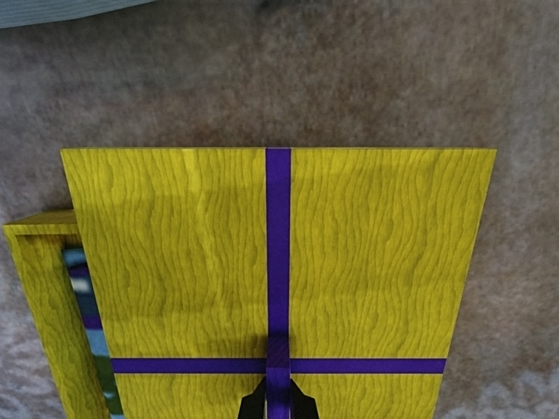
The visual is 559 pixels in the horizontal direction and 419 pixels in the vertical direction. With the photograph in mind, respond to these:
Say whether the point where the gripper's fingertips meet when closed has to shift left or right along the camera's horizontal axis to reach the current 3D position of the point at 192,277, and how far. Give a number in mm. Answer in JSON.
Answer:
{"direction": "left", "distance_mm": 54}

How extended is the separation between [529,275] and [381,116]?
228 millimetres

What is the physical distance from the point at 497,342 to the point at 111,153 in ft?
1.33

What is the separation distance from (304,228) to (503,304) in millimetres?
266

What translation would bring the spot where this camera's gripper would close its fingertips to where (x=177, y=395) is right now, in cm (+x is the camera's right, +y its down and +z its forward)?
(-7.5, 2.0, 1.5)

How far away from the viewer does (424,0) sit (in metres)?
0.19

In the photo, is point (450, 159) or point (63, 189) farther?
point (63, 189)

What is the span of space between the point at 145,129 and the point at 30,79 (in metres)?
0.10

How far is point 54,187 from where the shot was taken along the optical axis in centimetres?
22.4

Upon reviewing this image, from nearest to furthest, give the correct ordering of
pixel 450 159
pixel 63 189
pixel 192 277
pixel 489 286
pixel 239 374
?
pixel 450 159 < pixel 192 277 < pixel 239 374 < pixel 63 189 < pixel 489 286

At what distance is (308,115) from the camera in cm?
20.9

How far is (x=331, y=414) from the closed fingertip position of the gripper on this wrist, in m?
0.06

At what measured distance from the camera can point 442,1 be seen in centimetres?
18.8

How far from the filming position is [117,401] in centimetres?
26.5

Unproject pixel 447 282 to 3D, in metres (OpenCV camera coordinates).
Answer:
(0.106, 0.046, 0.157)

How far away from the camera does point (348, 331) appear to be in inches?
6.59

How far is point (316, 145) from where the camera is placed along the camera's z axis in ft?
0.71

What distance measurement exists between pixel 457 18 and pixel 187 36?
209 mm

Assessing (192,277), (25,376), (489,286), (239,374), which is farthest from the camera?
(25,376)

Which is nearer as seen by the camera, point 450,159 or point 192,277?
point 450,159

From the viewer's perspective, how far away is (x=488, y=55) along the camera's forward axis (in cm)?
19.8

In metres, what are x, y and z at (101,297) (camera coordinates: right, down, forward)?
(-0.115, 0.057, 0.160)

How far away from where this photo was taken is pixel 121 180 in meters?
0.14

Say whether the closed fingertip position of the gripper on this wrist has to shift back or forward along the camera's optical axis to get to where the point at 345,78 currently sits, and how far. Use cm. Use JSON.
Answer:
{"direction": "forward", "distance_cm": 3.3}

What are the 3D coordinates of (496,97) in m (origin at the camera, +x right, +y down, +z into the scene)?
(0.181, -0.093, 0.207)

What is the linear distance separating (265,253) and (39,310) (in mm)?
210

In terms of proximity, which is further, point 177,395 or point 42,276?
point 42,276
